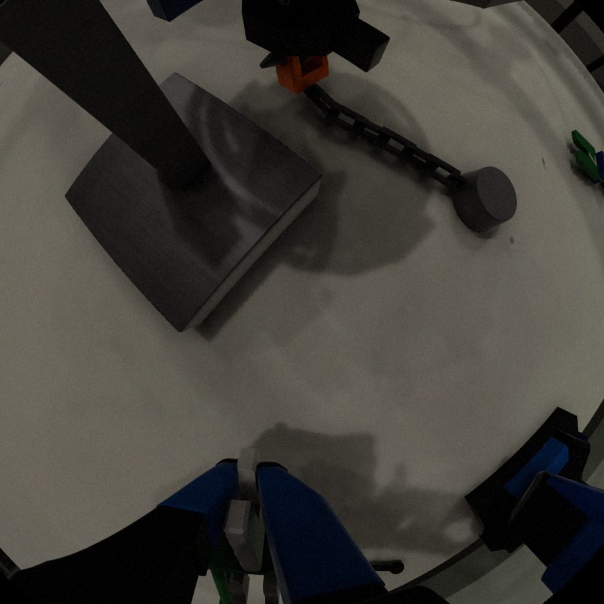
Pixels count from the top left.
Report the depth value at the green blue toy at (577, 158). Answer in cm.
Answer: 11.9 cm, roughly.
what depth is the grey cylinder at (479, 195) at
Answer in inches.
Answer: Somewhere near 4.3 in.
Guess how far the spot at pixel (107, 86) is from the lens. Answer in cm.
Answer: Close to 3.5 cm.
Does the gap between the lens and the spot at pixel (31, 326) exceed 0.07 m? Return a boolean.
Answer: true
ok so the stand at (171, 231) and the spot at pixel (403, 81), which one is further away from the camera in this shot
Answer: It would be the spot at pixel (403, 81).
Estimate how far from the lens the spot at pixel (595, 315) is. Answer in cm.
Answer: Close to 13.9 cm.
